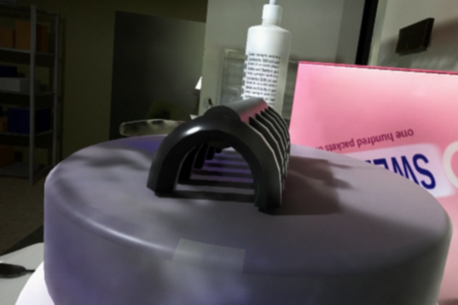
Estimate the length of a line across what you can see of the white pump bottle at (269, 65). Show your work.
Real size ≈ 7.6 cm
Edges: (244, 63), (287, 68)
Size in pixels = √((287 - 244)² + (68 - 63)²) = 43 px
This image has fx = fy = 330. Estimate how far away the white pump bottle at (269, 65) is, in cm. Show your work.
Depth = focal length · real size / size in pixels = 330 · 7.6 / 43 = 58.3 cm
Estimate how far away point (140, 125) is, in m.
0.296
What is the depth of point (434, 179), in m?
0.179
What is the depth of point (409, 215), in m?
0.059
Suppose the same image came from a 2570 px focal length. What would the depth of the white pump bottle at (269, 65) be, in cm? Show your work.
Depth = focal length · real size / size in pixels = 2570 · 7.6 / 43 = 454.2 cm
